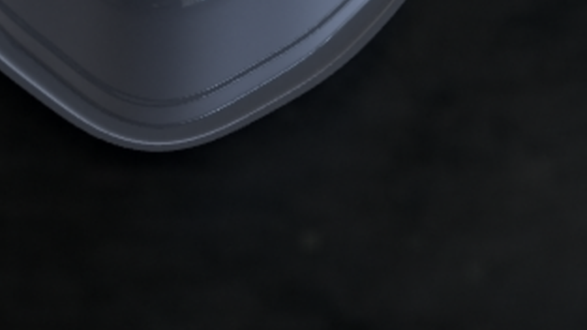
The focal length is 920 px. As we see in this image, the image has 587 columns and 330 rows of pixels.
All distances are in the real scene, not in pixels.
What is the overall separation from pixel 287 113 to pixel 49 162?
0.275 ft

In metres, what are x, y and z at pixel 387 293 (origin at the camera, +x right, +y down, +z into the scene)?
(0.030, 0.042, 0.297)

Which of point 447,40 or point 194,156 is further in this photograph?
point 447,40

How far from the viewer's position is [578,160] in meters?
0.33

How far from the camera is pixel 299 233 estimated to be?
303 millimetres

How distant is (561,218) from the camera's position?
319 millimetres

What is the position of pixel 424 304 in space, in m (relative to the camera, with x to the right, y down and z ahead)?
(0.042, 0.045, 0.297)

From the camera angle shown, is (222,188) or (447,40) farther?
(447,40)

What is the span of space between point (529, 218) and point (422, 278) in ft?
0.15

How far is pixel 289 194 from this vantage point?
12.17 inches

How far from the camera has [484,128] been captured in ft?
1.09

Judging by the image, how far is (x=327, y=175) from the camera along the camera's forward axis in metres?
0.31

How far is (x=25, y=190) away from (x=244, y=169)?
7.3 centimetres

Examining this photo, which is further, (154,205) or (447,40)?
(447,40)

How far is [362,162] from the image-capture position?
319mm

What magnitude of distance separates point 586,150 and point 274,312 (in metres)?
0.13

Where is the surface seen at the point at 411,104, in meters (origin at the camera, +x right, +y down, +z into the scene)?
(0.043, -0.022, 0.333)

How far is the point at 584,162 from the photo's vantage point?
0.33m

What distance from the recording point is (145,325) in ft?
0.92
